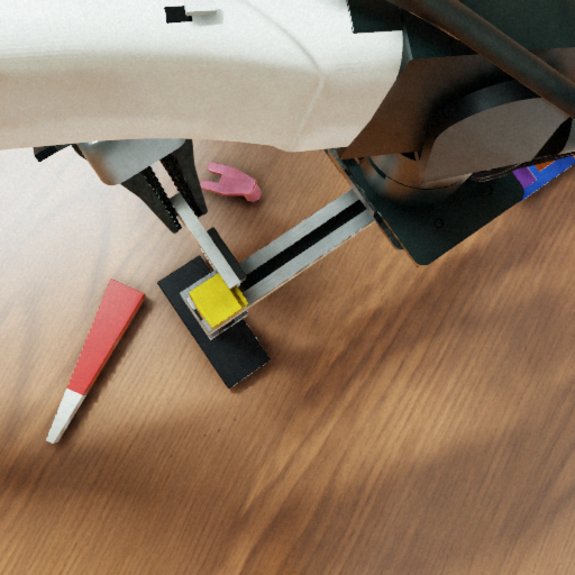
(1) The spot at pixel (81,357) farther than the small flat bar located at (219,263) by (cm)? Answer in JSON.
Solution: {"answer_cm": 12.1}
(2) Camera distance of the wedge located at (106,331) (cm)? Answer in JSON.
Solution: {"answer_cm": 48.9}
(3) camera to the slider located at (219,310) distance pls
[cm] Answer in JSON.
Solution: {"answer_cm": 35.9}
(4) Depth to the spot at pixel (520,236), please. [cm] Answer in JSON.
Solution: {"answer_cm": 55.5}
